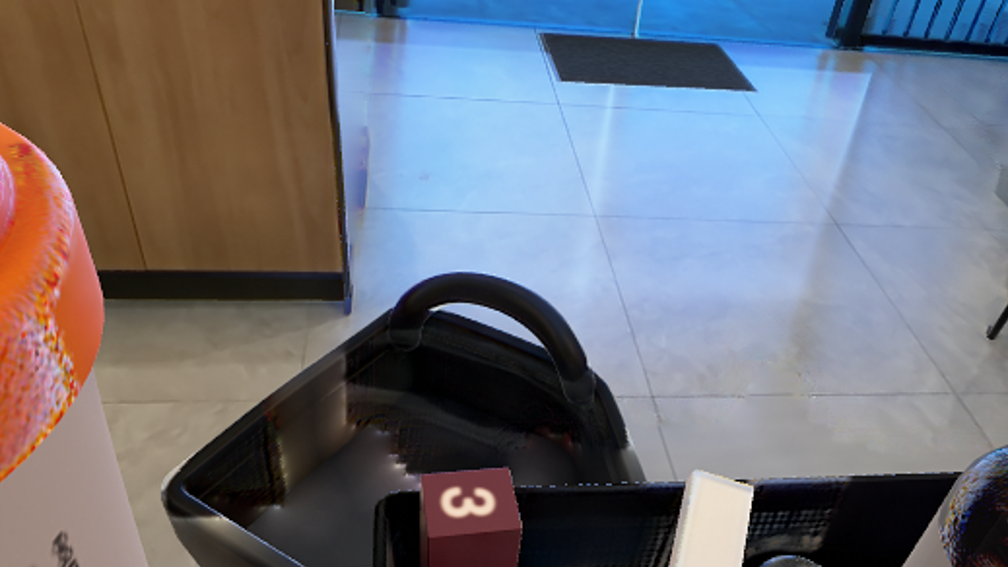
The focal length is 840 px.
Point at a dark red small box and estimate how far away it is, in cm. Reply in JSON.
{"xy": [465, 533], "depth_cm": 21.9}
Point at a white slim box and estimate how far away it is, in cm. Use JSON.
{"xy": [704, 544], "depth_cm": 24.9}
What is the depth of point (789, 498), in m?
0.276
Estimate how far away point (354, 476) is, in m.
0.705
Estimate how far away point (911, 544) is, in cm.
30.3
